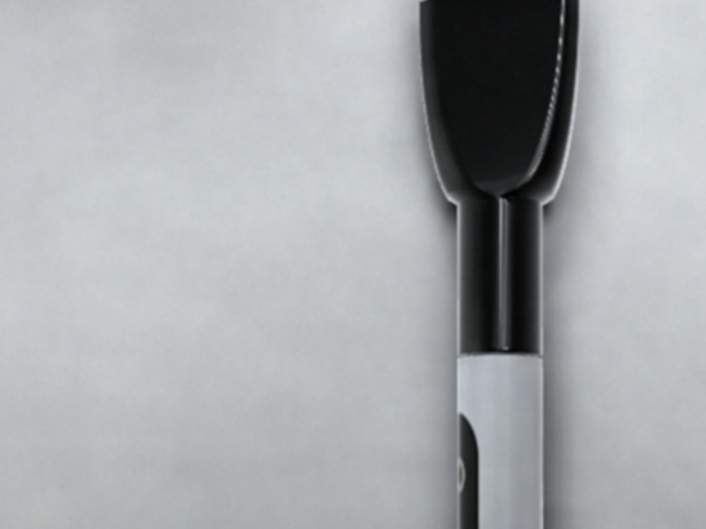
Input: What's the z-distance of the spot at pixel 200,237 from the camera? Reply in plain English.
Output: From the lens, the spot at pixel 200,237 is about 18.8 cm away.
Input: Distance of the spot at pixel 348,416 relative to the spot at pixel 427,22? Reply in plain English.
Output: The spot at pixel 348,416 lies at a distance from the spot at pixel 427,22 of about 4.9 cm.
Input: is the camera less than 40 cm away from the spot at pixel 427,22
Return a boolean.
Output: True
Input: How far away from the viewer does the spot at pixel 554,354 sit? Reply in plain English.
Output: From the viewpoint of this photo, the spot at pixel 554,354 is 18.2 cm away.
